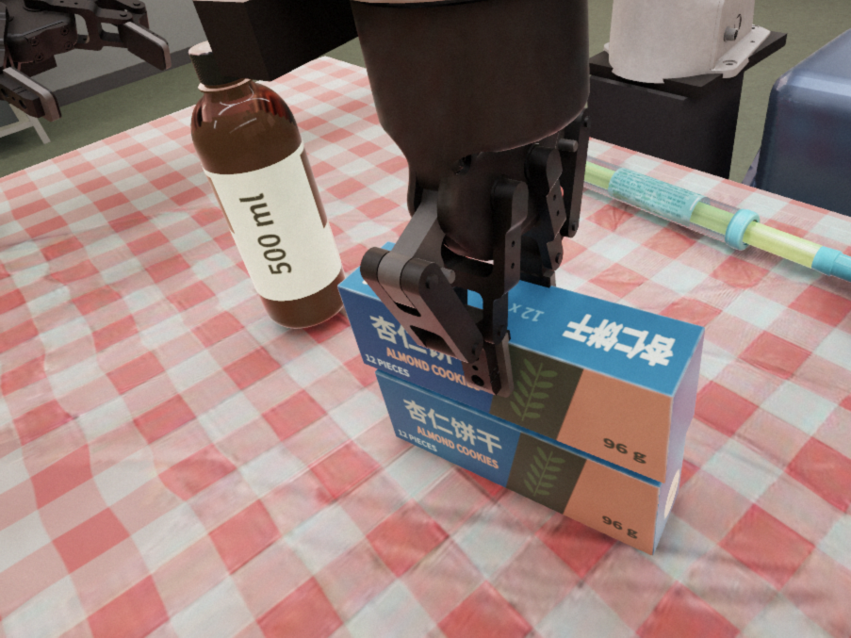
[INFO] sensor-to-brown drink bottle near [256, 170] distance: 38.4 centimetres
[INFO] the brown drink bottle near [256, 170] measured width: 6.3 centimetres
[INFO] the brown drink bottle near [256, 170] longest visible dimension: 17.7 centimetres
